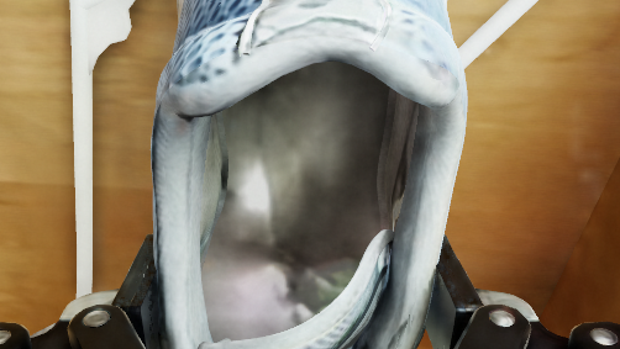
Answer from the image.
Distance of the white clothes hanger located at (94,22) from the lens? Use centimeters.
21.6 cm.
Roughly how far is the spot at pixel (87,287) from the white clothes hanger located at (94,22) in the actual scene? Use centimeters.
14.6 cm.
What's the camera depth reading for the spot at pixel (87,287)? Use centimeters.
29.7 cm.
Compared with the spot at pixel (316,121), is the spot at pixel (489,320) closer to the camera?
Yes.
